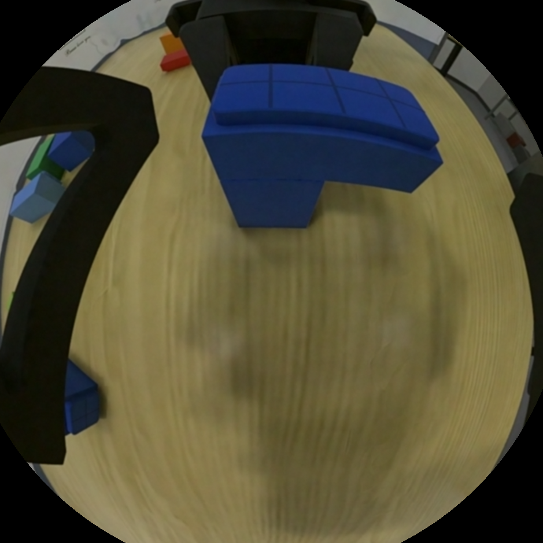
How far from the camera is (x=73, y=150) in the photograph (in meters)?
0.093

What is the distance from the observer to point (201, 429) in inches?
3.20

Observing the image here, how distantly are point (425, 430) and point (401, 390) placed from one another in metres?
0.046

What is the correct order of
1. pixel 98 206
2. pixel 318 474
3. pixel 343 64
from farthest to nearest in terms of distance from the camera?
pixel 318 474, pixel 343 64, pixel 98 206

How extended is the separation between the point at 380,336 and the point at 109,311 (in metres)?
0.144

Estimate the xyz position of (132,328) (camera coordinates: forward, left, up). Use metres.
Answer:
(0.089, 0.072, -0.030)

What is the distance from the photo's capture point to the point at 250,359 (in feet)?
0.287

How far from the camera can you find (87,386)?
74 mm

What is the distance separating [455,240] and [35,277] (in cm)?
17.2

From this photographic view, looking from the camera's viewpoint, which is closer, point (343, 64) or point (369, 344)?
point (343, 64)

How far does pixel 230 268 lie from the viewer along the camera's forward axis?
0.307 ft

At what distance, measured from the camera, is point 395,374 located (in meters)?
0.085

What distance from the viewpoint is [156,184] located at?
0.102 metres

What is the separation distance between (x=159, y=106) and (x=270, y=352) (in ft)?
0.642

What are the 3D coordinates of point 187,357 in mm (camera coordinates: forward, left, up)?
(87, 39, -41)

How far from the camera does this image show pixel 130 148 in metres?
0.030

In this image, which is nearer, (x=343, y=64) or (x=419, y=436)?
(x=343, y=64)
